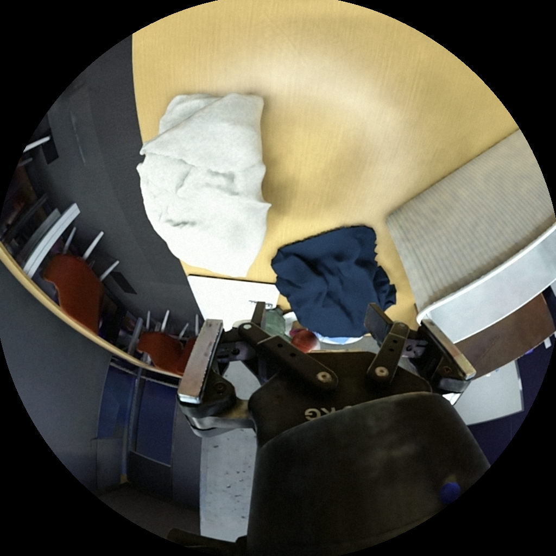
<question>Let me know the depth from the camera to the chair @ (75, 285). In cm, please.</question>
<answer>The chair @ (75, 285) sits about 85.4 centimetres away.</answer>
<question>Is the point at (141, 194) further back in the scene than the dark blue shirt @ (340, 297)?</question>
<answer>Yes</answer>
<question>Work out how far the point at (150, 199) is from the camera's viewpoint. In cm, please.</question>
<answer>The camera is 19.7 centimetres from the point at (150, 199).</answer>
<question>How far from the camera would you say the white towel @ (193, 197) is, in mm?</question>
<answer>The depth is 174 millimetres.</answer>
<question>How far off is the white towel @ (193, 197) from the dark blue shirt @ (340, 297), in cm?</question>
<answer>29.7 centimetres</answer>
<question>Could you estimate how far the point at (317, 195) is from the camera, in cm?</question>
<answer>It's roughly 24.2 centimetres from the lens.</answer>
